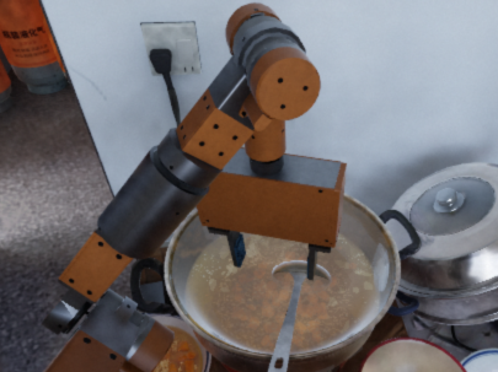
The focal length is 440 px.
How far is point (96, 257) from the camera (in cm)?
38.4
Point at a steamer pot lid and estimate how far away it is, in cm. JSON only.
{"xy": [474, 246], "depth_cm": 73.3}
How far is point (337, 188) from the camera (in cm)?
42.3
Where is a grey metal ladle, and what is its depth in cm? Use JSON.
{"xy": [293, 273], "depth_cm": 70.5}
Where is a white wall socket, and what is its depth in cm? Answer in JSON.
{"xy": [164, 38], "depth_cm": 73.0}
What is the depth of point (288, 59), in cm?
27.9
